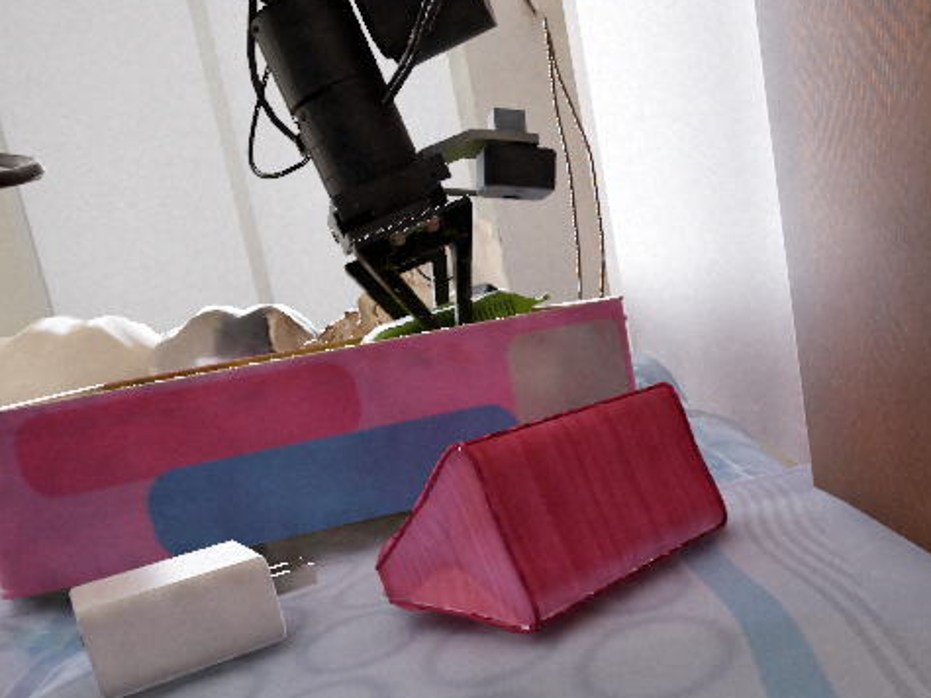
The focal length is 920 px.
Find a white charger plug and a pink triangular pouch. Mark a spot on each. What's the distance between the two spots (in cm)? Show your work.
White charger plug: pixel (198, 624), depth ≈ 25.3 cm
Pink triangular pouch: pixel (634, 485), depth ≈ 26.7 cm
Gap in the image plane ≈ 12.7 cm
Depth gap = 26.7 - 25.3 = 1.4 cm
Distance = √(gap in the image plane² + depth gap²) = √(12.7² + 1.4²) = 12.8 cm
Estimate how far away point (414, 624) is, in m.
0.26
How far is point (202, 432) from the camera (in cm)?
35.8
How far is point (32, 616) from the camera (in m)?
0.34
